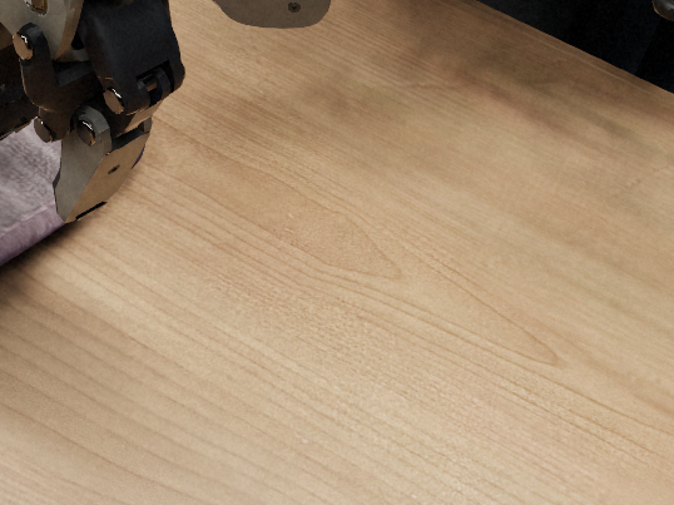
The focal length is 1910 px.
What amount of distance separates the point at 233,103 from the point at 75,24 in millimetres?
170

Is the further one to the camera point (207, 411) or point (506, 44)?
point (506, 44)

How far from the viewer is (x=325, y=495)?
0.558 meters

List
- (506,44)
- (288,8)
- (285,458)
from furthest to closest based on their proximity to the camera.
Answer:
(506,44)
(288,8)
(285,458)

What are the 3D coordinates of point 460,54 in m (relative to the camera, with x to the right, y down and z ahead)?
(0.045, -0.072, 0.701)

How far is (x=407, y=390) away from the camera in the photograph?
23.15 inches

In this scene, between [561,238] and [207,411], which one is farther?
[561,238]

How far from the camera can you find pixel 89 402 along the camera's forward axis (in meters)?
0.573

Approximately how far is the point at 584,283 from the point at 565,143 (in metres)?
0.067

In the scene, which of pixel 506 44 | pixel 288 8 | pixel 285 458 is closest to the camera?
pixel 285 458

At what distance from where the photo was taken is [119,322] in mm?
596

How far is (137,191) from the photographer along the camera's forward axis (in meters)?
0.637

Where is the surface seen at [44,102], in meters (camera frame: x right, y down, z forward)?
(-0.080, -0.041, 0.519)

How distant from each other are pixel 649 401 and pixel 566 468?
0.039 meters

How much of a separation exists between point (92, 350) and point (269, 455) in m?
0.067

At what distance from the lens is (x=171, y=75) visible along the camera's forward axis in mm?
521

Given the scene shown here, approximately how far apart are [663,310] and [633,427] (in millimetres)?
51

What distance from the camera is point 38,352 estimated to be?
585mm

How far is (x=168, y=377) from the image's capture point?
1.912ft

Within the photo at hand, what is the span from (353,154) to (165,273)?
8.6 cm

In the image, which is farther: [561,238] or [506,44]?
[506,44]

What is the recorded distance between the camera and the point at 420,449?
1.879ft

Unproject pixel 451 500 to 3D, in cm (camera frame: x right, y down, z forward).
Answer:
(3.3, 7.2, 56.1)
